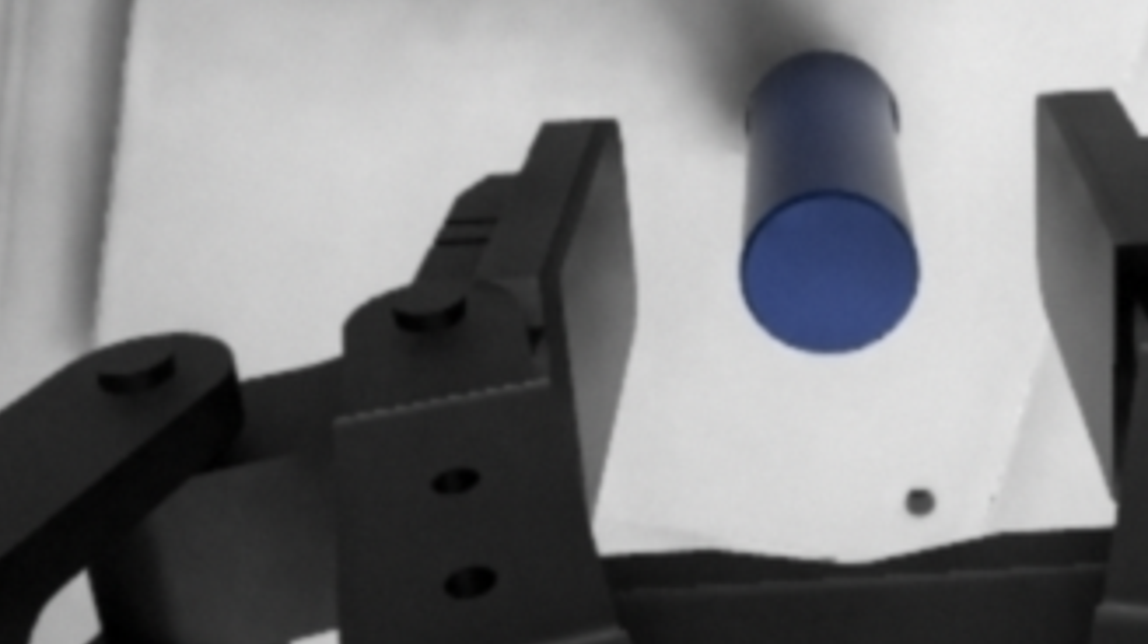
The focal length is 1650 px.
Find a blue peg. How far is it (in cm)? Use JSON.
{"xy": [827, 124], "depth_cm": 16.2}
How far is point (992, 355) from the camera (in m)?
0.20
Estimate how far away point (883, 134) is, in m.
0.17
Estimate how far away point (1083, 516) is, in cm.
21.3
